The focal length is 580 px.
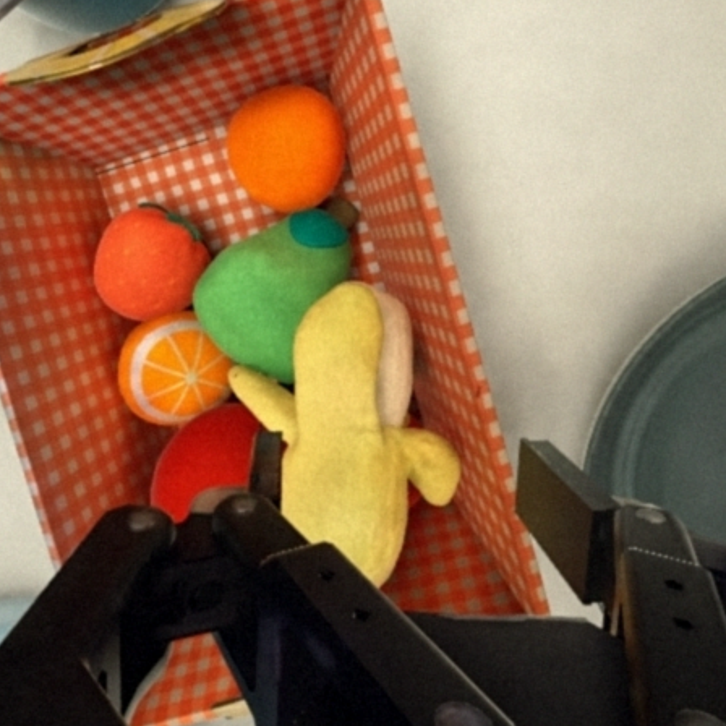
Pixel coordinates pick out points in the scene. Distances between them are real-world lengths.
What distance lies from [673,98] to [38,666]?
0.33 metres

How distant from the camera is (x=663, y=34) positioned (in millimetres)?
281

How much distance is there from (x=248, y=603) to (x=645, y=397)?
0.26 metres

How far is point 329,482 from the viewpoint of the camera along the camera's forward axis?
0.706 feet

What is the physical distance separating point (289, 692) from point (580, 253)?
0.27m

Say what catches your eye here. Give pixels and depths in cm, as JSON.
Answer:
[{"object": "orange fruit", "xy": [266, 145], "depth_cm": 23.5}, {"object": "yellow toy banana", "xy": [344, 417], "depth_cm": 20.8}, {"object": "red toy fruit", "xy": [135, 277], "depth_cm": 24.3}]

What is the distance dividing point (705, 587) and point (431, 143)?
0.792 ft

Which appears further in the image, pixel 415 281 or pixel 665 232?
pixel 665 232

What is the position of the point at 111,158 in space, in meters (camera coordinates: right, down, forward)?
(-0.127, -0.104, 0.269)

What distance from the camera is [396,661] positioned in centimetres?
7.6

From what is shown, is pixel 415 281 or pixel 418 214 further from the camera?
pixel 415 281

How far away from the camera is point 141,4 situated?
251 millimetres

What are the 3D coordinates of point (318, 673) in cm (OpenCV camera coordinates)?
(-0.8, 4.6, 9.7)

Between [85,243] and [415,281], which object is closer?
[415,281]

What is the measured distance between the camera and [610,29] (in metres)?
0.28

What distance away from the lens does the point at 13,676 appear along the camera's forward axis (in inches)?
2.80

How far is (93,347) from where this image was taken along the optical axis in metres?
0.26

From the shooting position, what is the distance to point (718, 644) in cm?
8.6
